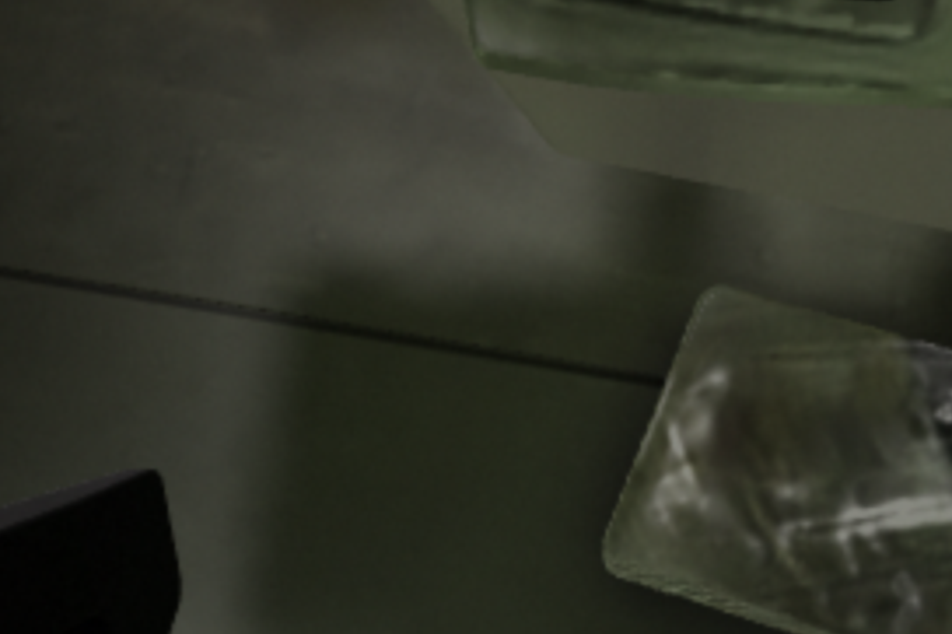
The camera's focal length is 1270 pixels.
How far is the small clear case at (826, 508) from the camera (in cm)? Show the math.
Real size ≈ 5.4 cm
Edges: (787, 630), (884, 329)
Apparent size = √((884 - 787)² + (630 - 329)²) = 316 px
Distance = focal length · real size / apparent size = 1270 · 5.4 / 316 = 21.7 cm
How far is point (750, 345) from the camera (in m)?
0.219
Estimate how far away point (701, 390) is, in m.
0.216
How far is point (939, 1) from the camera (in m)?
0.129
